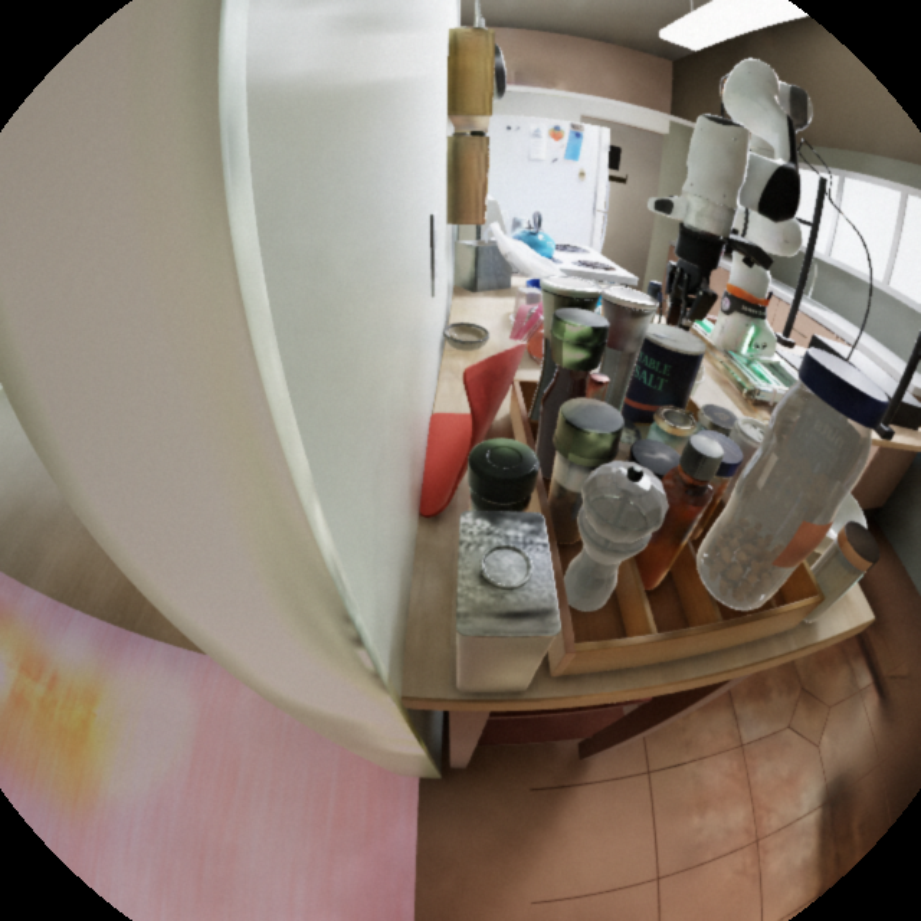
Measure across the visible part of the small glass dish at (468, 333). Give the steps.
True span: about 7.9 cm
Edge pixels: (445, 336), (488, 336)
Span in the image = 488 - 445 = 43 px
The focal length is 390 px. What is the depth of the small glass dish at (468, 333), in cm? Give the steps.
Distance from the camera = focal length * true span / span in the image = 390 * 7.9 / 43 = 71.7 cm
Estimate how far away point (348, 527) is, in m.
0.138
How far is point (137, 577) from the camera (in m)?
0.128
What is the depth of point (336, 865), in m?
0.583
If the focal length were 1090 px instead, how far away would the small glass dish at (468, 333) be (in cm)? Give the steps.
Distance from the camera = focal length * true span / span in the image = 1090 * 7.9 / 43 = 200.3 cm
